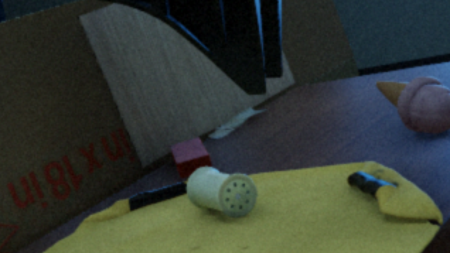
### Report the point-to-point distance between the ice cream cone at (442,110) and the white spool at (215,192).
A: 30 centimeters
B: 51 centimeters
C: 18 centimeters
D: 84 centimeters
C

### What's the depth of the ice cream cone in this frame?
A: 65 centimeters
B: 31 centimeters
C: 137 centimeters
A

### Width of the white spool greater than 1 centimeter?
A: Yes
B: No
A

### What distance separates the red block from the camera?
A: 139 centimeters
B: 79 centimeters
B

